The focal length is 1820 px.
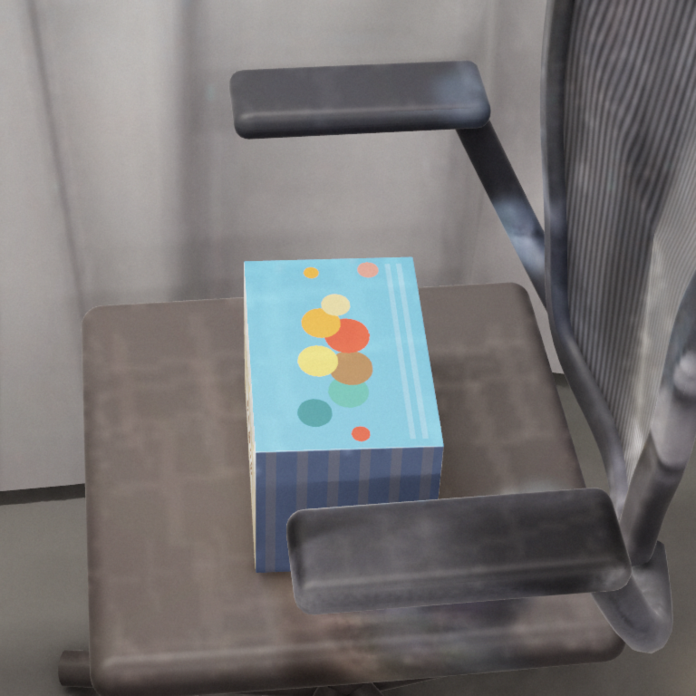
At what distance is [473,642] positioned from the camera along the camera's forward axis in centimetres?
153.5

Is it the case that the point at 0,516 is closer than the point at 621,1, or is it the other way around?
the point at 621,1

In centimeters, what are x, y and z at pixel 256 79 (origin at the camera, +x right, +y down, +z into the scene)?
(-8.8, -26.0, 176.9)

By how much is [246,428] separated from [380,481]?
0.23 m

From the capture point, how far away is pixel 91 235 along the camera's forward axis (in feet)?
6.48

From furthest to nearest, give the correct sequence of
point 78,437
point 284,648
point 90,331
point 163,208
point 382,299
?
point 78,437
point 163,208
point 90,331
point 382,299
point 284,648

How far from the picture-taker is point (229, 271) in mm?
2102

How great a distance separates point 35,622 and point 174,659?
0.61 m

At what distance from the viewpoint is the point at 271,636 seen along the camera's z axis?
152.8 cm

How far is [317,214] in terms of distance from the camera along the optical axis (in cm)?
204.5

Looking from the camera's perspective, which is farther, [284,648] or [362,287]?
[362,287]

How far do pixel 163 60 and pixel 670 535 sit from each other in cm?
86.0

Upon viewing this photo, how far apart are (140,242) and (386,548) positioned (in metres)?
0.74

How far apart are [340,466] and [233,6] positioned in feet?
1.93

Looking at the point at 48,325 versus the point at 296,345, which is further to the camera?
the point at 48,325

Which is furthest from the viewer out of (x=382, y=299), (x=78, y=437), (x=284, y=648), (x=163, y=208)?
(x=78, y=437)

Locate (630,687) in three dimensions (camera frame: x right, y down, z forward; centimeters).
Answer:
(31.5, 37.9, 203.8)

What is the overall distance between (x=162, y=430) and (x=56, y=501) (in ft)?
1.83

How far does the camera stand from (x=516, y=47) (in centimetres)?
202.9

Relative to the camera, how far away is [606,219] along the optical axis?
64.90 inches

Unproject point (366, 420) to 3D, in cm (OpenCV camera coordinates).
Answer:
(1.5, 6.0, 150.6)

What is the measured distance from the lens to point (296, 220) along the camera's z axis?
2052mm

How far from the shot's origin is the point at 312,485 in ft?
4.95
